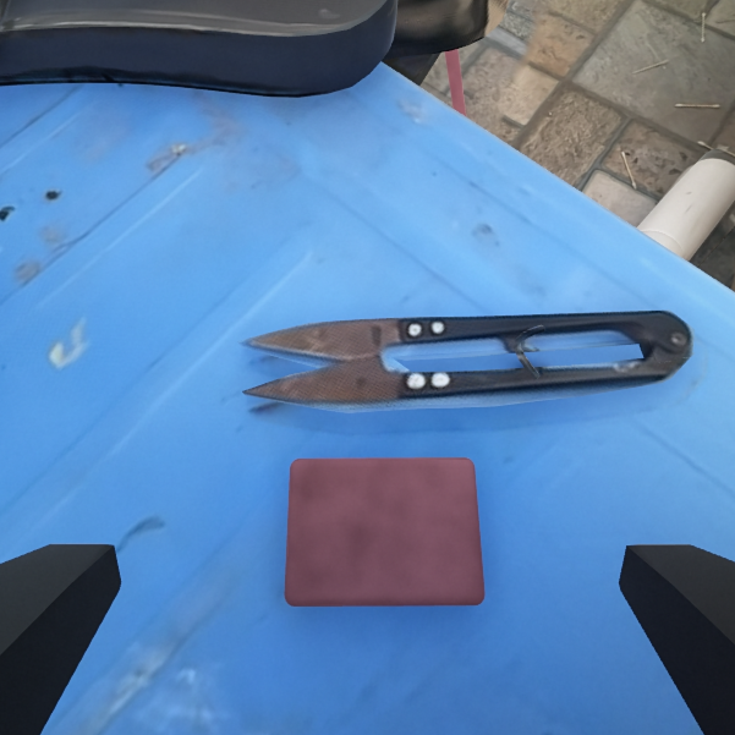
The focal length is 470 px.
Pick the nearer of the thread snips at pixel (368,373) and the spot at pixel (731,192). the thread snips at pixel (368,373)
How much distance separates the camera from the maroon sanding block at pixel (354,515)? 12.3cm
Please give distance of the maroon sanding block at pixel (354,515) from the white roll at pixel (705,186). 83.5cm
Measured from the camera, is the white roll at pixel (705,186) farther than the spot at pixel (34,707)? yes
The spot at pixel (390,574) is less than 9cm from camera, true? no
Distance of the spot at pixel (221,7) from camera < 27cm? yes
